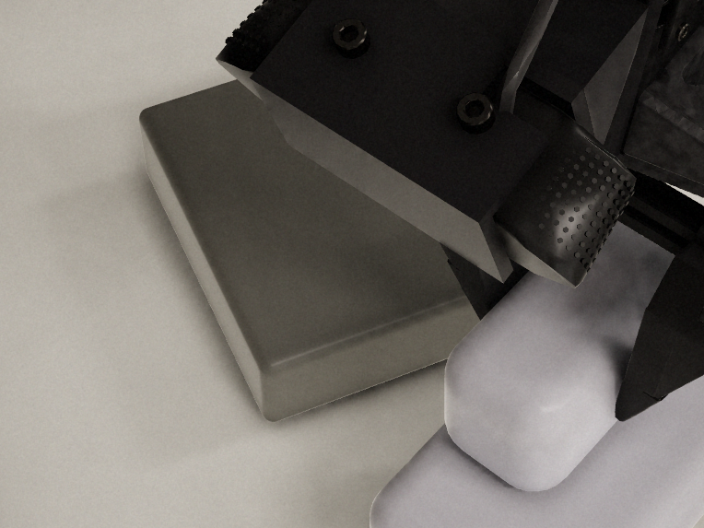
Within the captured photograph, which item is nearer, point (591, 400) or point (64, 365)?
point (591, 400)

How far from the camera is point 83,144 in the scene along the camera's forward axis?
25.87 inches

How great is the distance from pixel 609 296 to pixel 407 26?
161 millimetres

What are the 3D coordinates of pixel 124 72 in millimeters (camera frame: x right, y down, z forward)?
(-86, -73, 678)

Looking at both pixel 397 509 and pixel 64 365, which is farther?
pixel 64 365

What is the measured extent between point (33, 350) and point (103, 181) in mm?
75

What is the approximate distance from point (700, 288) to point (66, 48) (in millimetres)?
346

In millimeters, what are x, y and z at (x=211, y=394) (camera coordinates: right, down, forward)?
(-47, 44, 593)

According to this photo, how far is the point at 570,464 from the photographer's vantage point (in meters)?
0.481

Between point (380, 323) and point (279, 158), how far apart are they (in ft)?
0.248

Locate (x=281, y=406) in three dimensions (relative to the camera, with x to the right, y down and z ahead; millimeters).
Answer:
(-23, 46, 577)

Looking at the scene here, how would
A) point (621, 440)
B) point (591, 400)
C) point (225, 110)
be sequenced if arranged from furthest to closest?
1. point (225, 110)
2. point (621, 440)
3. point (591, 400)

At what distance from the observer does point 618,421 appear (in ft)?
1.644

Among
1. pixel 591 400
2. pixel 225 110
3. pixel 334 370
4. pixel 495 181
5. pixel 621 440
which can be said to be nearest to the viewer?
pixel 495 181

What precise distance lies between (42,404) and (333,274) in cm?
10.6

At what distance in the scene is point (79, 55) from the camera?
68.3 cm

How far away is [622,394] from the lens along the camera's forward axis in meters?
0.474

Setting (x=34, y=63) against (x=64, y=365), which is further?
(x=34, y=63)

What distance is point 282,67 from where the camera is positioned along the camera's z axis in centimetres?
33.9

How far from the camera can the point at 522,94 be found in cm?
32.9

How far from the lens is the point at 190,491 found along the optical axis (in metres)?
0.571

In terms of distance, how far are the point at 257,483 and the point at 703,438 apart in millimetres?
151

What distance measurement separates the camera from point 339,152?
342 millimetres
